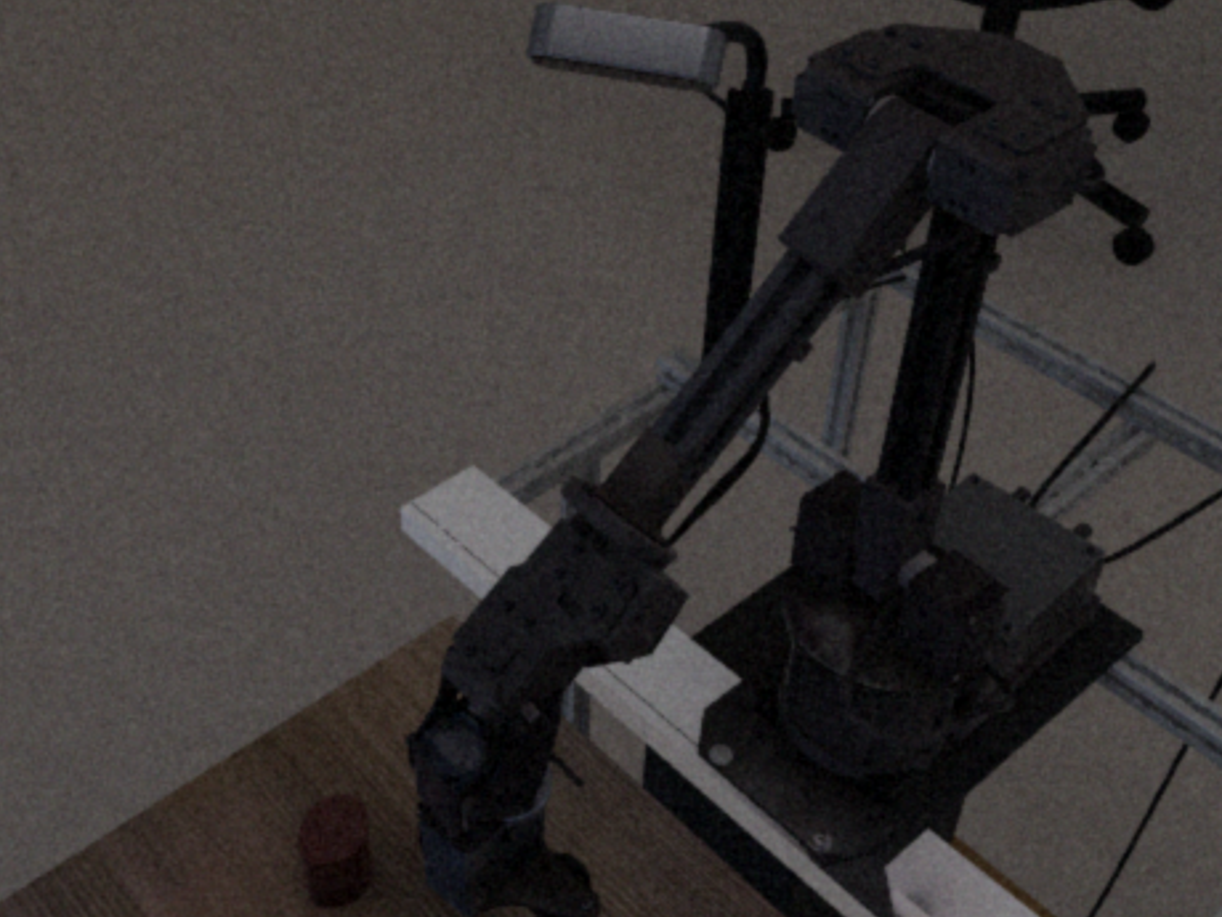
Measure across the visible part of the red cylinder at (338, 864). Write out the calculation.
Real size ~ 5.3 cm
Endpoints: (328, 797), (344, 905)
Size in the image = sqrt((344 - 328)**2 + (905 - 797)**2) = 109 px
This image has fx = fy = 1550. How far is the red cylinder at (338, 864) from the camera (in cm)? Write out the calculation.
Distance from the camera = focal length * real size / size in the image = 1550 * 5.3 / 109 = 75.4 cm
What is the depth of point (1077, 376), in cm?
107.4
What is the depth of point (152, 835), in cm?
79.3
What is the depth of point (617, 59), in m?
0.703
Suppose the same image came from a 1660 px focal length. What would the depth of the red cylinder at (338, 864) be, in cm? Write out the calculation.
Distance from the camera = focal length * real size / size in the image = 1660 * 5.3 / 109 = 80.7 cm
